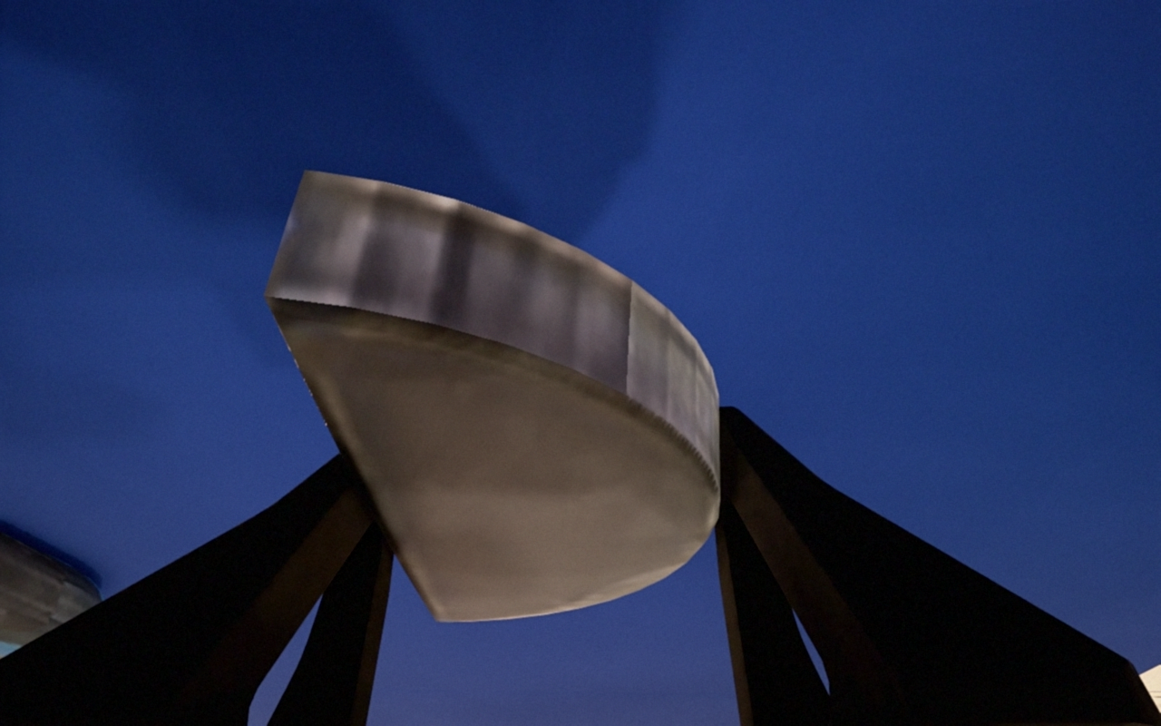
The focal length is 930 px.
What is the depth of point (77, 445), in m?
0.26
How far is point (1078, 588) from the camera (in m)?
0.35
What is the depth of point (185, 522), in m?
0.31
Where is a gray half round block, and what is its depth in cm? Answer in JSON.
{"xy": [530, 466], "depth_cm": 11.4}
